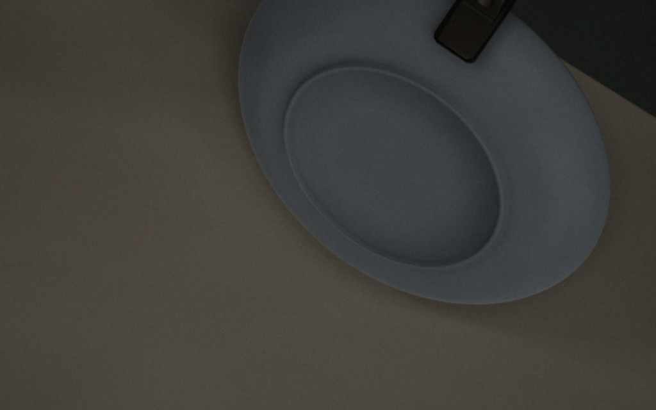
Say the depth of the spot at <643, 200>.
=> The camera is 976mm from the spot at <643, 200>.
Tell me the distance between the camera and the spot at <455, 11>.
=> Around 818mm.
Please tell me the depth of the spot at <305, 163> as seen from the camera.
=> Somewhere near 909mm.
how far away is the spot at <109, 250> from the camera in this shot
=> 975mm.
